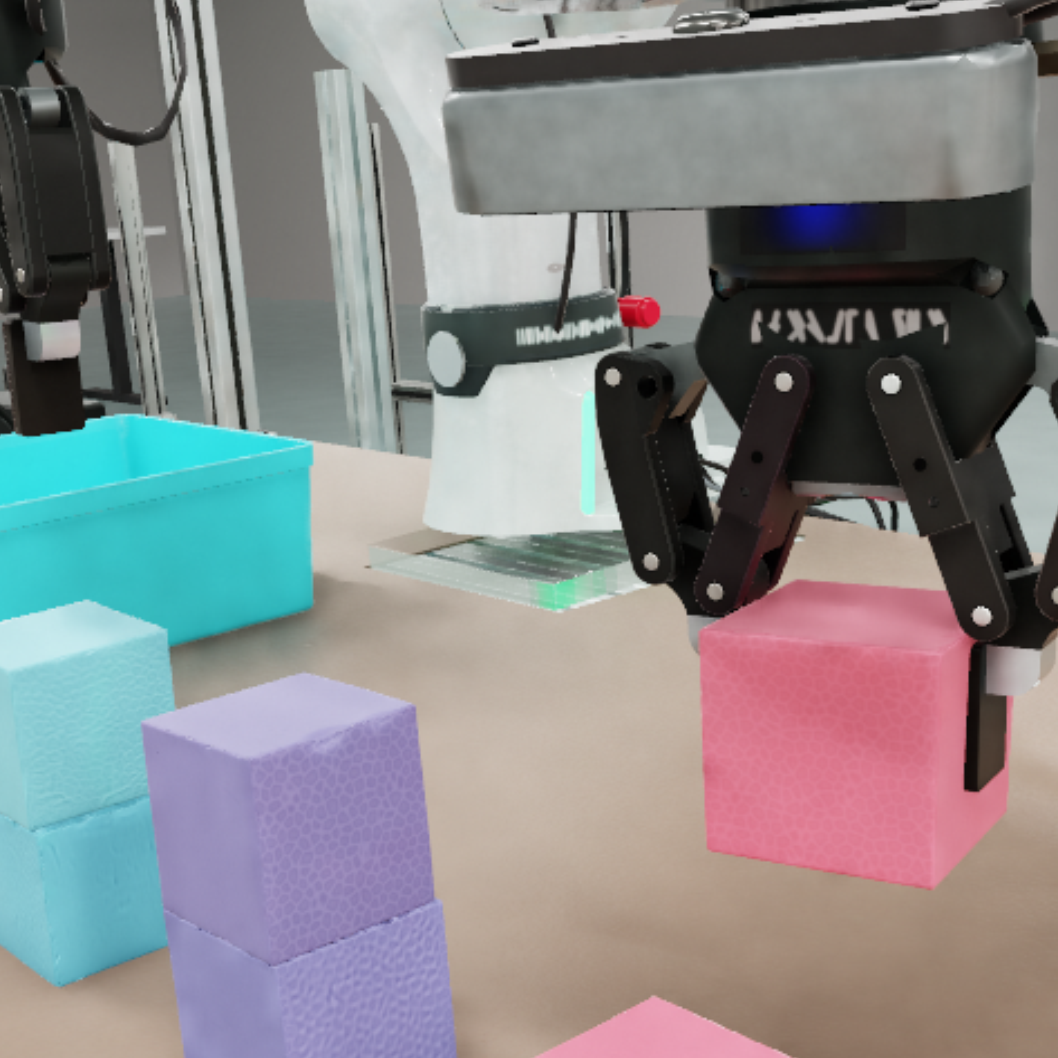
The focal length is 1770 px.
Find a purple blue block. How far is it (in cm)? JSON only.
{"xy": [363, 1023], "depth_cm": 51.3}
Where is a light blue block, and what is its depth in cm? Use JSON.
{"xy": [90, 667], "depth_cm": 60.3}
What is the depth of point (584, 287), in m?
1.086
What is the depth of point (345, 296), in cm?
203.2
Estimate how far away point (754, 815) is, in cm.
43.6
